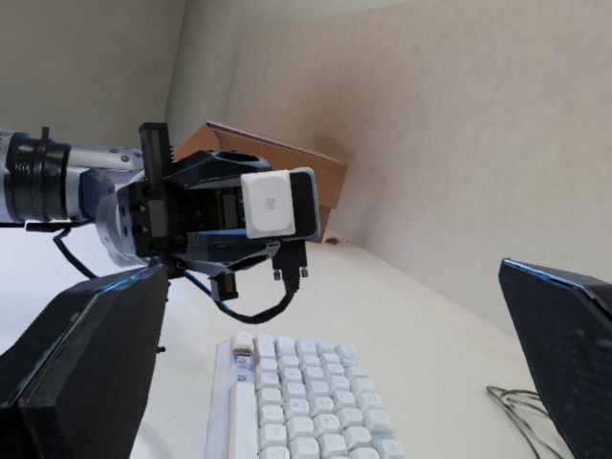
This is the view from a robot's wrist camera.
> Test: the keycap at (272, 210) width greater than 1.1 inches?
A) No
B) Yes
A) No
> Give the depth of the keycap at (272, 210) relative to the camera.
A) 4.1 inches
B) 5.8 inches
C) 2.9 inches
B) 5.8 inches
